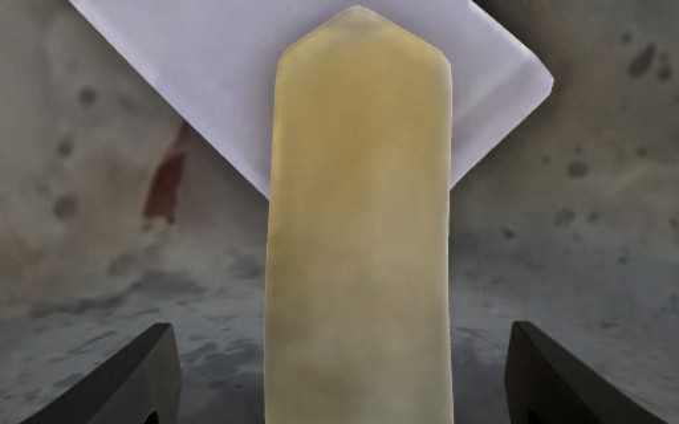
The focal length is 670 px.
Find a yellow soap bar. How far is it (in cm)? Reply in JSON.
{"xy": [373, 131], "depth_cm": 13.3}
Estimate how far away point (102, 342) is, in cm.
21.3
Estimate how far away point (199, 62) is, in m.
0.139
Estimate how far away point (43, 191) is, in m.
0.162
